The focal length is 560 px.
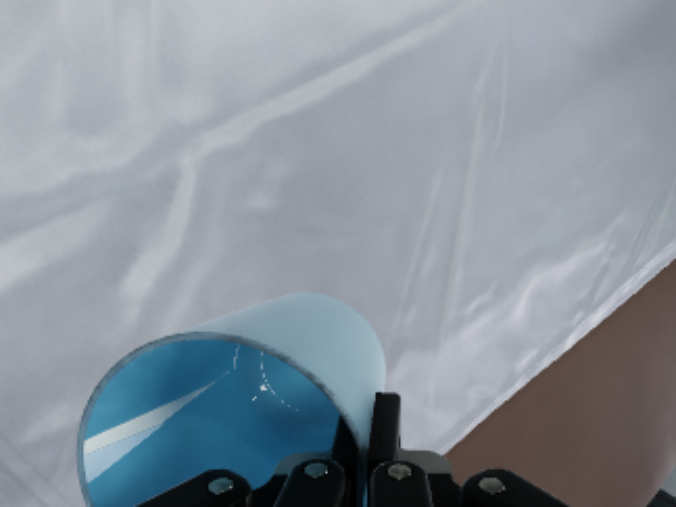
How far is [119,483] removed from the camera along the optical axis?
16.1 centimetres

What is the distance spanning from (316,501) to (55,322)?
265mm

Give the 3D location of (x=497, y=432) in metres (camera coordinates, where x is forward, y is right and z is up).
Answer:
(0.537, 0.163, -0.180)

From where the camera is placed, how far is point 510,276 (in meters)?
0.494

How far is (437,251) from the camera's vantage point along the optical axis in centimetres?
44.8

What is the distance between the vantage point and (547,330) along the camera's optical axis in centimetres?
53.3

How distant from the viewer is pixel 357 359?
0.535 ft

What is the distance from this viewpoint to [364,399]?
5.78 inches

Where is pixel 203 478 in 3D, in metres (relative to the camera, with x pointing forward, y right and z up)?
(0.116, -0.026, -0.046)

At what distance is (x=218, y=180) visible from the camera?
1.150ft

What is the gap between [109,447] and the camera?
0.520 ft

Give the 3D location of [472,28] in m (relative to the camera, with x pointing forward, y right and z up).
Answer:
(0.420, 0.106, 0.170)

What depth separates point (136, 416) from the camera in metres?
0.167
